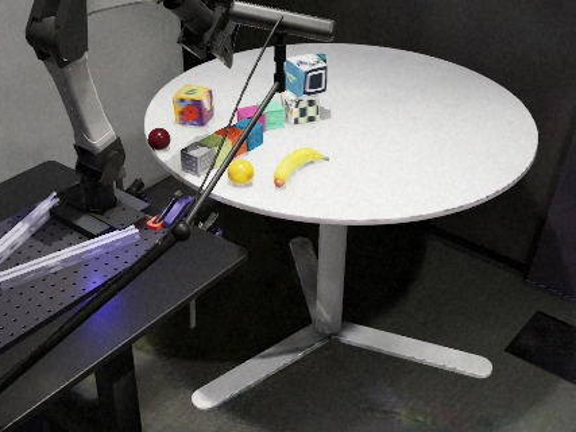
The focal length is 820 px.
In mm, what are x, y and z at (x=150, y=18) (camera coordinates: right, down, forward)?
(-485, -697, 2875)

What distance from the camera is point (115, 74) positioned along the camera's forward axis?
9.290 feet

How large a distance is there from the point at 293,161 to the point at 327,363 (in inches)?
31.04

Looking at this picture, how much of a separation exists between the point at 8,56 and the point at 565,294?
6.207 feet

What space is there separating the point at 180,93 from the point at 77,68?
602mm

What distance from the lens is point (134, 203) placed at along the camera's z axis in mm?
1635

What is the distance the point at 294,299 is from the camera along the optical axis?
262.6cm

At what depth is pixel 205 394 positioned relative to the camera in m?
2.252

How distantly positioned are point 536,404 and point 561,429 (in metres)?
0.102

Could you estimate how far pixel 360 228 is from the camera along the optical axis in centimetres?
297.0

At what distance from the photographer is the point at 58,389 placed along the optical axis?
1246 millimetres

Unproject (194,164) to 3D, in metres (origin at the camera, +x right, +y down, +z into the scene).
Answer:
(-0.207, -0.116, 1.815)

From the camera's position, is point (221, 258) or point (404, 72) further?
point (404, 72)

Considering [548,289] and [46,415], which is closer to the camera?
[46,415]

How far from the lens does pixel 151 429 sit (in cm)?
215.7

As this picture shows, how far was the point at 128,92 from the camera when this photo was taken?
2913 mm
